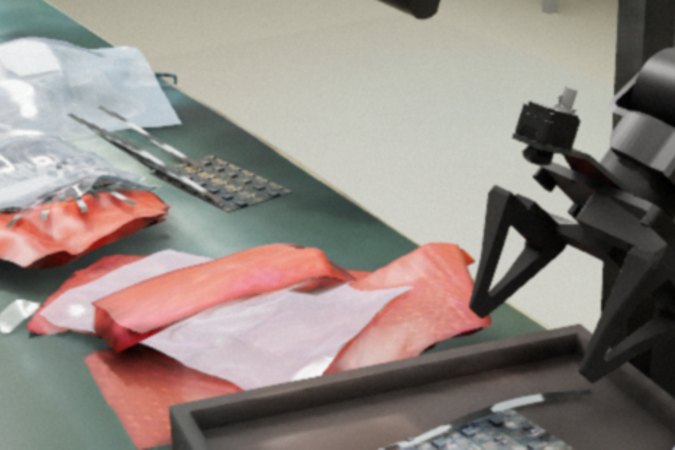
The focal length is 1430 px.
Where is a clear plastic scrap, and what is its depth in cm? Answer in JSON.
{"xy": [22, 308], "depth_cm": 108.4}
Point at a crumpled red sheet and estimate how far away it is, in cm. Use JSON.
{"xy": [81, 230], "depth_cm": 119.1}
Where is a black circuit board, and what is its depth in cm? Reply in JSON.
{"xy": [232, 190], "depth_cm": 132.5}
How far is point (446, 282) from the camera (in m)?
1.038
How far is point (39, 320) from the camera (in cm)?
107.5
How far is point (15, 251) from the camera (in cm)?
114.2
